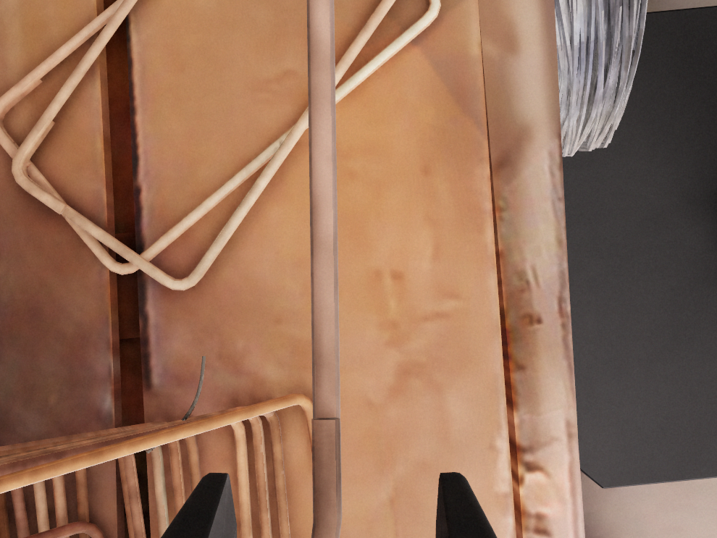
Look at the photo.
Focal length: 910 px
sensor-to-surface at [90, 405] distance (m) = 0.42
camera depth of the surface at [403, 174] (m) = 0.42
nearest pick (the surface at [453, 10], the surface at [663, 65]) = surface at [453, 10]
camera depth of the surface at [253, 400] (m) = 0.42
